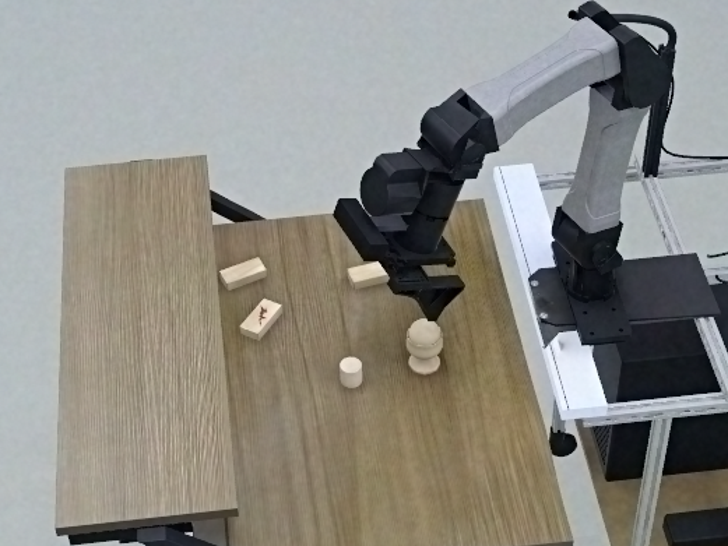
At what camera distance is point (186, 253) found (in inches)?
79.09

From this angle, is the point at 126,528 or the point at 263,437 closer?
the point at 126,528

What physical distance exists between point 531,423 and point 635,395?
51.4cm

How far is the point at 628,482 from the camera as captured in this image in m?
2.575

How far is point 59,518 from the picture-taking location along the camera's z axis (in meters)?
1.698

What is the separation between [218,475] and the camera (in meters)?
1.738

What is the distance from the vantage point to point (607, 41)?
5.865 ft

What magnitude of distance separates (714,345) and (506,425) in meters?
0.327

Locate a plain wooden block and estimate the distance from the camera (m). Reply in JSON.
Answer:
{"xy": [235, 279], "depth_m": 2.142}

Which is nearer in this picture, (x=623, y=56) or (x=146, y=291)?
(x=623, y=56)

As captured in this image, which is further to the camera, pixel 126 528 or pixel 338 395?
pixel 338 395

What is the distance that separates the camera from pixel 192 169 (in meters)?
2.133

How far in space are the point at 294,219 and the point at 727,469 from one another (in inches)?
35.32

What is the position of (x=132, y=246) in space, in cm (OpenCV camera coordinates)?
(-30.8, -3.5, 202.1)

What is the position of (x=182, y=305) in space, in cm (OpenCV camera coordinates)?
(-23.2, 4.1, 193.9)

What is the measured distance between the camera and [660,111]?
224.2 cm

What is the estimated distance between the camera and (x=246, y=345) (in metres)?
2.069

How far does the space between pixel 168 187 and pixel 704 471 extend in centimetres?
107.8
